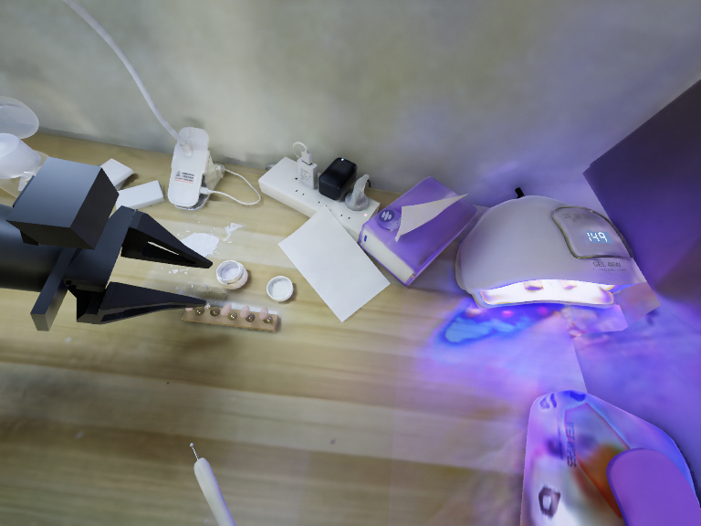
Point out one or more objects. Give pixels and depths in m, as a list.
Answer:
- black adapter (331, 180): 0.343 m
- purple tissue box (433, 208): 0.275 m
- white desk lamp (194, 154): 0.353 m
- white dotting pen (204, 476): 0.153 m
- white power strip (291, 190): 0.367 m
- white paper sheet (341, 257): 0.345 m

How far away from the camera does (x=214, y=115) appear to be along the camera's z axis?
367 mm

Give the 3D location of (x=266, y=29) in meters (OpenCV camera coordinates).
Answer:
(-0.098, -0.270, 0.269)

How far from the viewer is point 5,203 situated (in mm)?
340

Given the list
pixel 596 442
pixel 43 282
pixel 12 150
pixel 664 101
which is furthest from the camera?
pixel 664 101

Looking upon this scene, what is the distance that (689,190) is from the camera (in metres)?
0.245

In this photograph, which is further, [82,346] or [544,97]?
[544,97]

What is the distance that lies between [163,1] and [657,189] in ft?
1.978

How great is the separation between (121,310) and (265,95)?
0.319 metres

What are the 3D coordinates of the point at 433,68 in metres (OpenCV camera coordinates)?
(0.100, -0.235, 0.280)

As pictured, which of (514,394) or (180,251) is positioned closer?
(180,251)

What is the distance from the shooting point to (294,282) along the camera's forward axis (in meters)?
0.325

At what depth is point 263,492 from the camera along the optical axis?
22.1 centimetres

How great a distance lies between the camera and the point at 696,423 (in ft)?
0.683

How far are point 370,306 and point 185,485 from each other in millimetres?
256

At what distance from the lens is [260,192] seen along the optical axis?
0.397 m

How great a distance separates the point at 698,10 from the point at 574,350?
0.371 metres

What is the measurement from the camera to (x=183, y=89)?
13.34 inches
